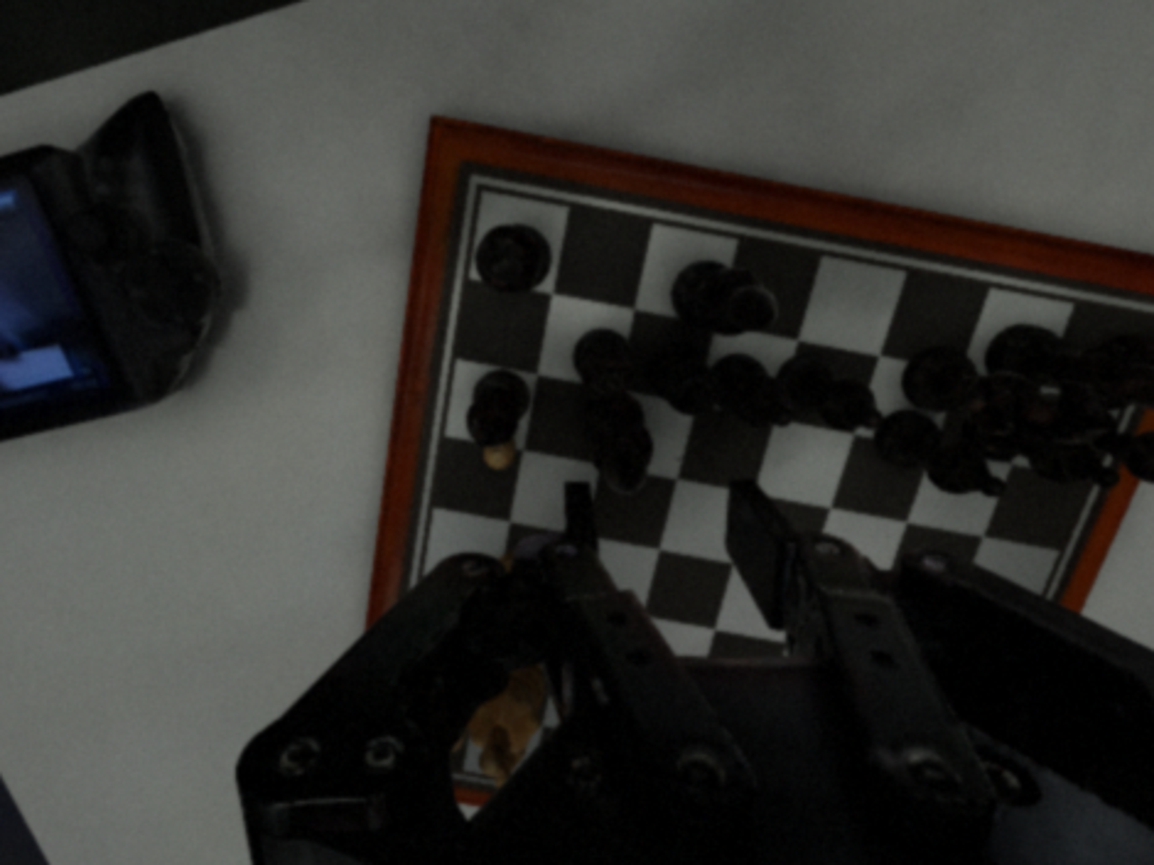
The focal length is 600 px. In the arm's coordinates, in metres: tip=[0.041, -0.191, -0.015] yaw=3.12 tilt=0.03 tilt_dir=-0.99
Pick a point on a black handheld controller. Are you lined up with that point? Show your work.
Black handheld controller: pixel (23, 330)
Going straight down, the gripper lands at: (635, 458)
Offset right in the image ~ -0.271 m
Offset up in the image ~ 0.042 m
Image right, in the arm's axes = (cos(yaw), sin(yaw)) = (cos(3.12), sin(3.12)) = (-1.000, 0.022)
Image up, in the arm's axes = (-sin(yaw), cos(yaw)) = (-0.022, -1.000)
Move = offset right * image right + offset up * image up = -0.271 * (-1.000, 0.022) + 0.042 * (-0.022, -1.000) = (0.270, -0.048) m
Target = tip + move = (0.041, -0.191) + (0.270, -0.048) = (0.311, -0.239) m
Distance to move = sqrt(0.270**2 + (-0.048)**2) = 0.274 m
Lined up (within 0.02 m)? 0.274 >= 0.02, so no
